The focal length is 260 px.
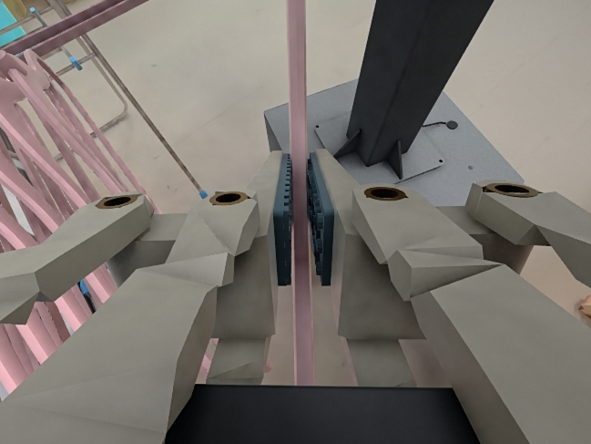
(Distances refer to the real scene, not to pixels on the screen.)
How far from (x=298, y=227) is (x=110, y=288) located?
0.127 m

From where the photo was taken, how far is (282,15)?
1470mm

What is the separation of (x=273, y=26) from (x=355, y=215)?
174.0 centimetres

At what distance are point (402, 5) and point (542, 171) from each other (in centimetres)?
98.0

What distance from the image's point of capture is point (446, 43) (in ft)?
1.422

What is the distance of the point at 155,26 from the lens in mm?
1468

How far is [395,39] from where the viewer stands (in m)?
0.439

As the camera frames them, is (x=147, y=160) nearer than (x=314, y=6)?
Yes

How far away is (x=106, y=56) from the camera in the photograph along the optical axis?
1373 mm

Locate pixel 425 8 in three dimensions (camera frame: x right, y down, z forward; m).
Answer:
(0.171, -0.282, 0.370)

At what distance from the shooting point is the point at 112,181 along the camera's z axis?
0.490 feet

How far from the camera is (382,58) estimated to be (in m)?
0.483

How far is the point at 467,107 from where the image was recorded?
116.2 centimetres

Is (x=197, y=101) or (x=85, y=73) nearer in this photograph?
(x=197, y=101)

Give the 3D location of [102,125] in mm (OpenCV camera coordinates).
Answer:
(-907, -445, 1172)

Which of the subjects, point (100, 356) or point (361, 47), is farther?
point (361, 47)

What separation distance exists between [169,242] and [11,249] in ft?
0.661
